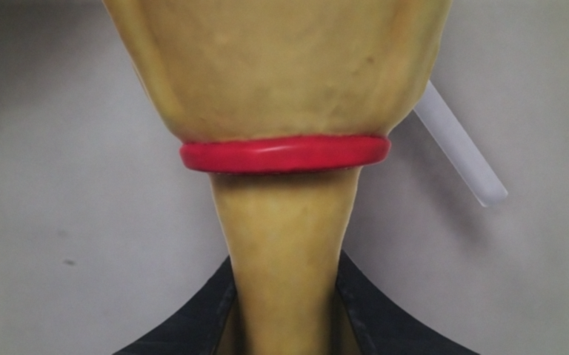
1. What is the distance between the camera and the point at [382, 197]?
about 18.4 cm
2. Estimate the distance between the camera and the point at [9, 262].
about 17.3 cm
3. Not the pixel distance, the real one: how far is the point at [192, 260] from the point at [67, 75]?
about 9.8 cm
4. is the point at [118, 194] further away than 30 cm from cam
no
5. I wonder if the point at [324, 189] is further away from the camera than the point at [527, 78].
no
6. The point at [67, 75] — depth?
about 17.3 cm
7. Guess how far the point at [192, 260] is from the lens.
about 17.9 cm
